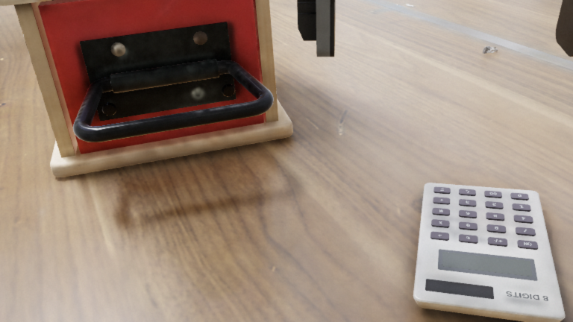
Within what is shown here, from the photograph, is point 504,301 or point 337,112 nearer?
point 504,301

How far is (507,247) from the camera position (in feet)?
0.771

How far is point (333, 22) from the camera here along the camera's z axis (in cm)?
19.7

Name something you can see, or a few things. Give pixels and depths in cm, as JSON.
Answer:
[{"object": "calculator", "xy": [461, 227], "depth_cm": 24.8}]

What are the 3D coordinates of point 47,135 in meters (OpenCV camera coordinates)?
(-0.166, -0.018, 0.380)

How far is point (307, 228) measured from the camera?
0.883 ft

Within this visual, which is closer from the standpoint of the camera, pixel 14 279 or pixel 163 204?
pixel 14 279

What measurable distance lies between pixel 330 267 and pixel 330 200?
0.052 m

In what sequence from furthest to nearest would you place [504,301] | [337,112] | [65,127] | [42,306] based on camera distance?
1. [337,112]
2. [65,127]
3. [42,306]
4. [504,301]

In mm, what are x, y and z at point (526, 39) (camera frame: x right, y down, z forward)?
(214, -109, 489)

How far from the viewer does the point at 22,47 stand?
0.567 m

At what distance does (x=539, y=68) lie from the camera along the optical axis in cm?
42.7

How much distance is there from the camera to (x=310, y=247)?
256 millimetres

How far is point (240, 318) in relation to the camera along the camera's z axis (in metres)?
0.220

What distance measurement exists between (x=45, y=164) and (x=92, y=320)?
0.152 metres

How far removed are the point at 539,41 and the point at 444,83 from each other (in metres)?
0.132

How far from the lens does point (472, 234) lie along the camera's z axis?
244mm

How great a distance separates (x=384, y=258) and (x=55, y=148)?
215mm
